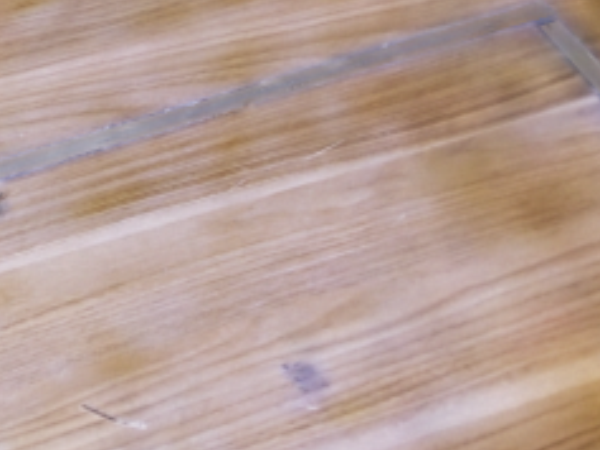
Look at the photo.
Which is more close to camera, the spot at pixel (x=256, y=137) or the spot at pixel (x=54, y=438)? The spot at pixel (x=54, y=438)
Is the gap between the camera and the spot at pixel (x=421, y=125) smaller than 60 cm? Yes
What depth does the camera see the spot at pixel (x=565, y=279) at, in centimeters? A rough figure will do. 42 cm
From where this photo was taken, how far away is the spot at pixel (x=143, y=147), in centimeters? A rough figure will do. 47 cm
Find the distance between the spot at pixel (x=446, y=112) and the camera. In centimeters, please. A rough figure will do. 49 cm
